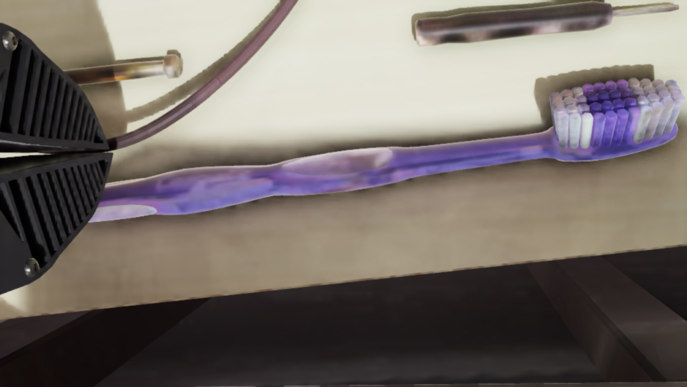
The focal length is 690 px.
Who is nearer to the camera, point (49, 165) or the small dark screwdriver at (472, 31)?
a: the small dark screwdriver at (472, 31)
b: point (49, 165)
b
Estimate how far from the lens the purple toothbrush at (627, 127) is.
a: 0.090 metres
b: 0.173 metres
b
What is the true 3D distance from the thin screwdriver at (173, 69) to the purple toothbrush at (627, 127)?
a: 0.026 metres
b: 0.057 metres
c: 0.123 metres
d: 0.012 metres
c
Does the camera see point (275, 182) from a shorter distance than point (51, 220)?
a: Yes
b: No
b
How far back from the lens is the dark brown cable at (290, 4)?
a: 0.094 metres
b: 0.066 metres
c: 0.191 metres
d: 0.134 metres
c
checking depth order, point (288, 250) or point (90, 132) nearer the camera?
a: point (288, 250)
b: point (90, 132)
b
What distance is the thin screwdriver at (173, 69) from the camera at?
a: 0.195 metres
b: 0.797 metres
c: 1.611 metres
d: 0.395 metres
a
